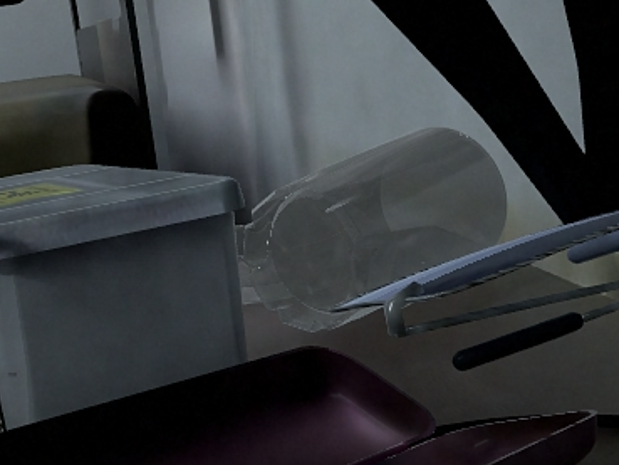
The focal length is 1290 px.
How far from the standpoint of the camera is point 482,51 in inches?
8.75

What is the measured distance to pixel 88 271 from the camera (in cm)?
38.1

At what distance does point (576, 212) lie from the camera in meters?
0.236

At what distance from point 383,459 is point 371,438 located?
4.0 centimetres

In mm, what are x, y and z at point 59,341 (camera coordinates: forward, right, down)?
(379, -74, 32)

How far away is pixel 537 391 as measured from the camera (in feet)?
1.394

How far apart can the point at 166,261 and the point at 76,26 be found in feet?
5.558

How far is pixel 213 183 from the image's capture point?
1.312ft

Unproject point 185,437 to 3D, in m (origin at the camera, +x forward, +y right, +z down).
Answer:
(0.342, -0.033, 0.055)

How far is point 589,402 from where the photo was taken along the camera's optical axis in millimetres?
408

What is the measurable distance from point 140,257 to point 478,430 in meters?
0.115

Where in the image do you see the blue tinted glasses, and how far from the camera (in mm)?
[582,232], 204 mm

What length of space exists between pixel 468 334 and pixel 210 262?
14.4cm

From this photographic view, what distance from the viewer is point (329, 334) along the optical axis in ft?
1.753

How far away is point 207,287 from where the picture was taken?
403 mm
